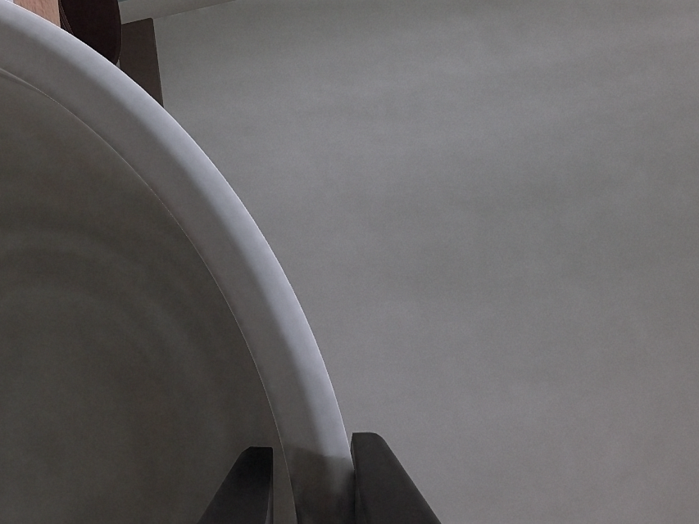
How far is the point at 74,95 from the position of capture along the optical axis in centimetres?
10.5

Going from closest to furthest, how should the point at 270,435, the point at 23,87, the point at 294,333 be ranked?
1. the point at 294,333
2. the point at 23,87
3. the point at 270,435

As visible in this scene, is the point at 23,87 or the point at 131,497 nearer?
the point at 23,87

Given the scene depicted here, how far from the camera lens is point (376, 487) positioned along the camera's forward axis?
0.093m

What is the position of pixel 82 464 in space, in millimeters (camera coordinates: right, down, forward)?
(-43, 33, 161)

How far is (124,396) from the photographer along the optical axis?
0.517 feet

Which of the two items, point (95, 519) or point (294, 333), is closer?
point (294, 333)

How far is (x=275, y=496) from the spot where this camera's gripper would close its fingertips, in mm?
33

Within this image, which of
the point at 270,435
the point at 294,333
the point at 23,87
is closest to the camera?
the point at 294,333

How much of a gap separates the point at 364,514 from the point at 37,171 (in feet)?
0.287

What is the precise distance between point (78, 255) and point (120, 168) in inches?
0.97

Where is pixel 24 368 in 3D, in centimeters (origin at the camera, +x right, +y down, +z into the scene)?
(-5.3, 1.7, 16.3)

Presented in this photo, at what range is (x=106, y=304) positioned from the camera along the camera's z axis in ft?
0.517

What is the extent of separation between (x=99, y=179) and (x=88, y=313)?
0.024 m

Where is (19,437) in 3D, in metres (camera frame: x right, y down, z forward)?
(-0.054, 0.029, 0.165)

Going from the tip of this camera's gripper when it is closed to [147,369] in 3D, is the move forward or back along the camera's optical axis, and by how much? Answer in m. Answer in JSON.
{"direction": "forward", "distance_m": 0.043}

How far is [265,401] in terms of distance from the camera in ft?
0.475

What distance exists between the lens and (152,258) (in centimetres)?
15.1

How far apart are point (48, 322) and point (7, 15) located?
66 millimetres

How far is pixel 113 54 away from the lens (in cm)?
159.8

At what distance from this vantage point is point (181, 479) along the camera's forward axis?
0.156 meters

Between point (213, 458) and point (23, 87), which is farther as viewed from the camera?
point (213, 458)

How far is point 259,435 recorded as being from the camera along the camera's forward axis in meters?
0.147

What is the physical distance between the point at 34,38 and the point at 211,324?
0.056 m

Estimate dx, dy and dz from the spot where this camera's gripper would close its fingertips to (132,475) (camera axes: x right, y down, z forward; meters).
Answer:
(-0.030, 0.009, 0.044)
